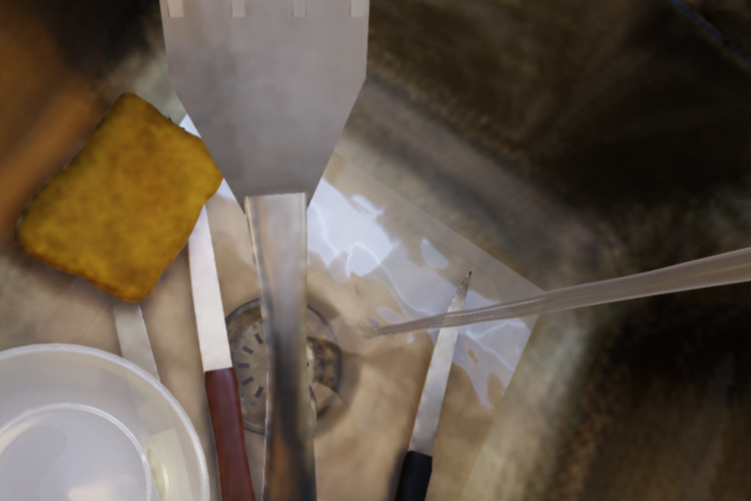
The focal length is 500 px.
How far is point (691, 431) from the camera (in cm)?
21.9
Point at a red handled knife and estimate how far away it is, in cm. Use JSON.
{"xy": [232, 460], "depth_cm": 23.2}
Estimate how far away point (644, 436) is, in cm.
23.7
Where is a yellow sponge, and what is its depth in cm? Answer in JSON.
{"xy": [136, 230], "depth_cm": 21.4}
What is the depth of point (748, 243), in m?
0.23
